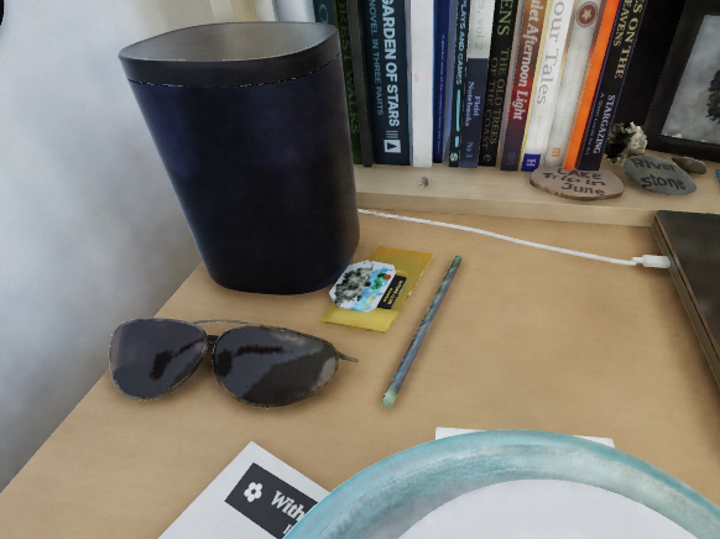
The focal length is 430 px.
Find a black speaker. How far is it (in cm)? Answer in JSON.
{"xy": [209, 104], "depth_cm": 23.4}
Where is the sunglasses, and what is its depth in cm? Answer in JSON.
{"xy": [267, 380], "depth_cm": 25.0}
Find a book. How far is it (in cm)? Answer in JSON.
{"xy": [488, 148], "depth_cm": 44.2}
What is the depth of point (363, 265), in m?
0.347
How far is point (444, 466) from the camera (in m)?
0.135
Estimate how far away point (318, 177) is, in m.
0.278
